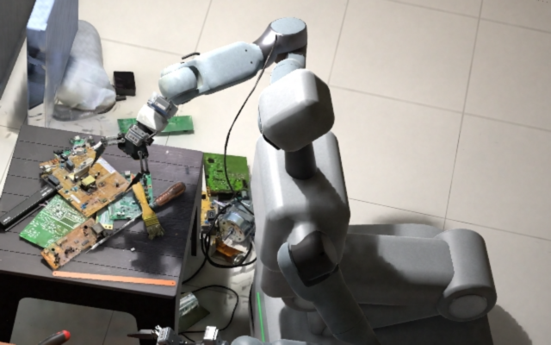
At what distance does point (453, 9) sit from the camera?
19.082 feet

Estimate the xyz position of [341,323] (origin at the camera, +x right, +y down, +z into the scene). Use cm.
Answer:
(15.1, 34.5, 417.7)

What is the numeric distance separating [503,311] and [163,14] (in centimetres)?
146.2

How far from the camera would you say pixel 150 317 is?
4573mm

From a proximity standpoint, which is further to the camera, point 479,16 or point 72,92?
point 479,16

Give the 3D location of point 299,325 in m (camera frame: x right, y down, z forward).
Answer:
(0.060, 0.387, 4.611)

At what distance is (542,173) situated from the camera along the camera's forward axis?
5390 millimetres

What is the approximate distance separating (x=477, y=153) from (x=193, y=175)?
105.1 centimetres

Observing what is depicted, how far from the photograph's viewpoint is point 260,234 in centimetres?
427.9

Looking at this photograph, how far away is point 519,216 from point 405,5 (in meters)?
0.898

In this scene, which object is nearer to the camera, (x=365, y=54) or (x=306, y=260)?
(x=306, y=260)

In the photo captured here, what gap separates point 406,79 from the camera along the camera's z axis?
5.591m

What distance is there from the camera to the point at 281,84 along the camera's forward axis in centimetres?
406.6

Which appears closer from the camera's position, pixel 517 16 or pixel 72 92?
pixel 72 92

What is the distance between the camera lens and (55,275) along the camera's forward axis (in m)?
4.504

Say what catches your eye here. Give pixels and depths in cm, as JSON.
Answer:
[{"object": "blue-grey panel", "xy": [58, 25], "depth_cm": 516.1}, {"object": "yellow handled paint brush", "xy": [150, 216], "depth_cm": 462.9}, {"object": "white rounded bag", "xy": [91, 78], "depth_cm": 539.6}, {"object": "green circuit board", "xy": [40, 231], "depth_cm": 457.9}, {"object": "long black bar", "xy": [10, 217], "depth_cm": 458.4}, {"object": "narrow brown circuit board", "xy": [75, 243], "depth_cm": 456.4}]

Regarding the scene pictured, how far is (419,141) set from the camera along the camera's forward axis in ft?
17.813

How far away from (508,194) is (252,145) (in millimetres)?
763
